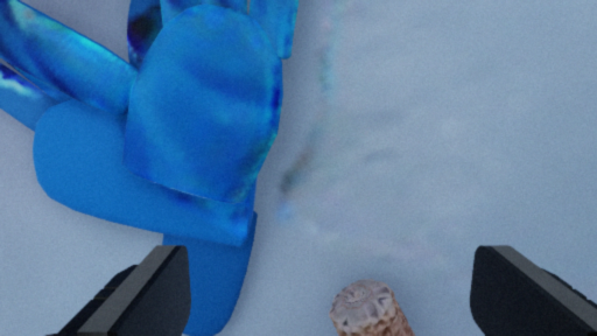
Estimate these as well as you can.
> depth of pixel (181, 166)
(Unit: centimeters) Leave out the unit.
17.9
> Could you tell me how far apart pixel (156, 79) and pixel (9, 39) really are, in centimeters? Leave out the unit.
7.6
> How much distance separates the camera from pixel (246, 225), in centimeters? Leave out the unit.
20.3
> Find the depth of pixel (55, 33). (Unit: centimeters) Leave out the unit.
17.8
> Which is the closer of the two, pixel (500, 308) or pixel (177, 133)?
pixel (500, 308)
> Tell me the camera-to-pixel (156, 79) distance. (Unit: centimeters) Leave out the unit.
17.6
